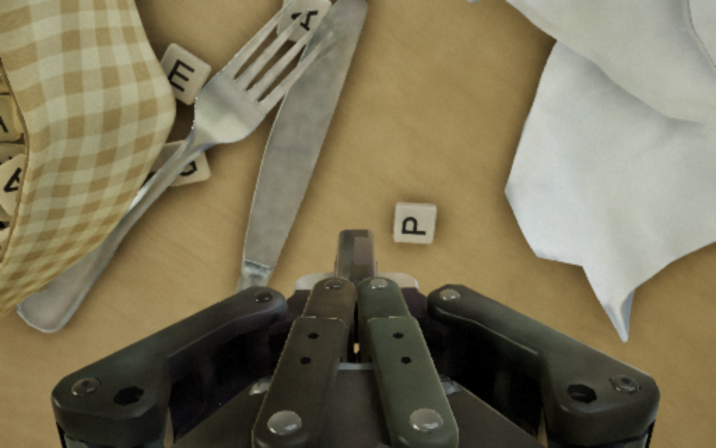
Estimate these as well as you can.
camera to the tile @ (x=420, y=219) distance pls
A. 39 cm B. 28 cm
B. 28 cm
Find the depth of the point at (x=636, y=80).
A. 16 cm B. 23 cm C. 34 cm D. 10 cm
B. 23 cm
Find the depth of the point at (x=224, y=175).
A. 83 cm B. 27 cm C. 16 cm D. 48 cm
B. 27 cm
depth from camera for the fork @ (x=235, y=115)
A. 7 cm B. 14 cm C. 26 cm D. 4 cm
C. 26 cm
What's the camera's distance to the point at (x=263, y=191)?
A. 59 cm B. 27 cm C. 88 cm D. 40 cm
B. 27 cm
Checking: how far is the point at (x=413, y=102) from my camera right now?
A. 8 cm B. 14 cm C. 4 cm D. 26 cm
D. 26 cm
